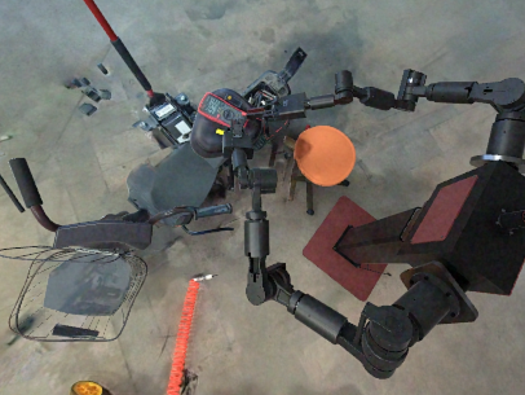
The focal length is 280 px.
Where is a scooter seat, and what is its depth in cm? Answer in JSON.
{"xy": [211, 148], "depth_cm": 109.6}
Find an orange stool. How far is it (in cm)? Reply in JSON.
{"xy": [321, 148], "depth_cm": 142.3}
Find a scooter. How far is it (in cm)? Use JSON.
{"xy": [123, 223], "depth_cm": 75.3}
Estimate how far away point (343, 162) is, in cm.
141.7
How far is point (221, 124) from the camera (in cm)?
110.7
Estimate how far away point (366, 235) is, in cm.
136.9
